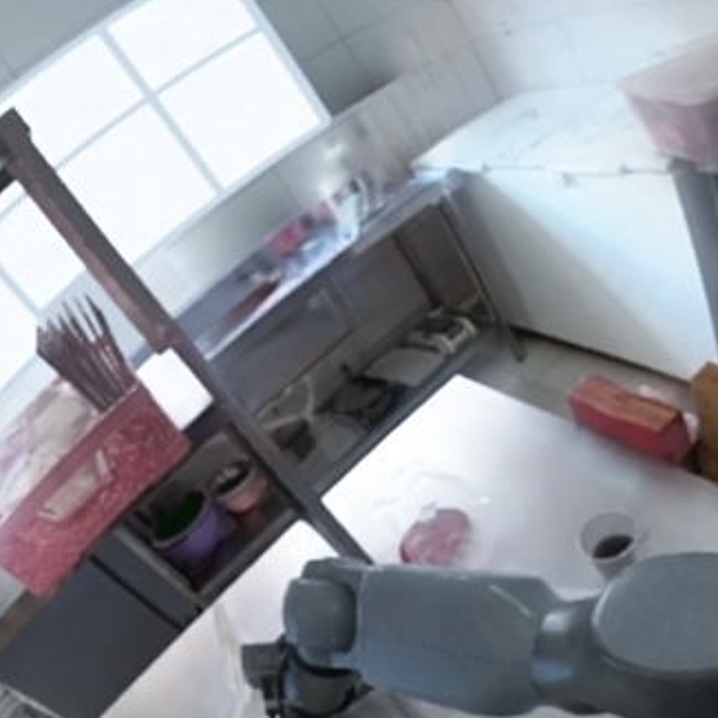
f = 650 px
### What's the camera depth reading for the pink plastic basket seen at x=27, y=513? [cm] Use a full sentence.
The depth of the pink plastic basket seen at x=27, y=513 is 57 cm.

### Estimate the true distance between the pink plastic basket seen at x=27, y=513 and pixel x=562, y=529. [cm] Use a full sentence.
The direct distance between the pink plastic basket seen at x=27, y=513 and pixel x=562, y=529 works out to 67 cm.

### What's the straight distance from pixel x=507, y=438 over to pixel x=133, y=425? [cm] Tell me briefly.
Straight-line distance, pixel x=507, y=438 to pixel x=133, y=425: 64 cm.

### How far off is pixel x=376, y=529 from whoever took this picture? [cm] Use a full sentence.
Pixel x=376, y=529 appears at a camera distance of 104 cm.

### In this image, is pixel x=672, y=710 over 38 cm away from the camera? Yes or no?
No.

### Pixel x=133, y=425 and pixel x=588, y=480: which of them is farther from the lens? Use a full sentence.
Of the pair pixel x=133, y=425 and pixel x=588, y=480, the one farther out is pixel x=588, y=480.

